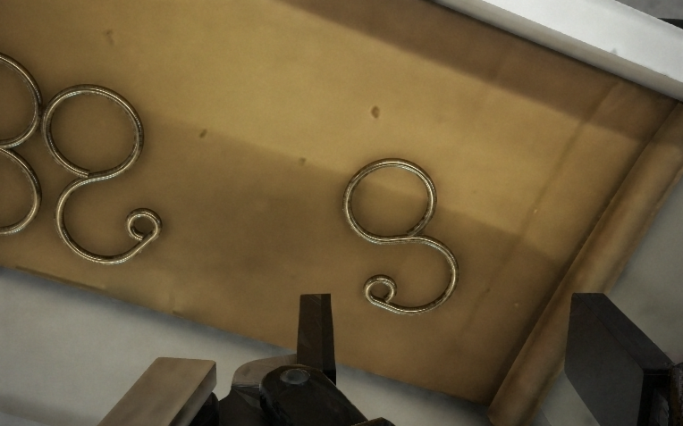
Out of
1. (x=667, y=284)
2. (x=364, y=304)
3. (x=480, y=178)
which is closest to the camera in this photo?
(x=667, y=284)

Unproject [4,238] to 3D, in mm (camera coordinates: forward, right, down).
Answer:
(273, -129, 10)

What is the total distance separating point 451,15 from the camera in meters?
0.24

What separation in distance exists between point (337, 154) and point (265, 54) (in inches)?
1.76

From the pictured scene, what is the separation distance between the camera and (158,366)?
0.12 meters

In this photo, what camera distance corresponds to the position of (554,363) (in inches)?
11.25

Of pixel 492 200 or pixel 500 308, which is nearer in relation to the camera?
pixel 492 200

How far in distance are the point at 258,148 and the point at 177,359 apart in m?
0.15

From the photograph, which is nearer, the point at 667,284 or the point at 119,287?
the point at 667,284

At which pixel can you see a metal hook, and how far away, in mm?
(453, 278), 284 mm

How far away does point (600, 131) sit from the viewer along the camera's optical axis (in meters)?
0.26

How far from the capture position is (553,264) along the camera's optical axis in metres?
0.29

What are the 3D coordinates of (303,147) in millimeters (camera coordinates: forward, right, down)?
(262, -14, -24)

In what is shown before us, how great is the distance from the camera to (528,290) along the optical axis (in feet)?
0.96

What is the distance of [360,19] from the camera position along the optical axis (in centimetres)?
24.0

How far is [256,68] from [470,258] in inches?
4.43

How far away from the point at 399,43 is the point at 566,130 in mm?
70

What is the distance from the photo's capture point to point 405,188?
27.0 centimetres
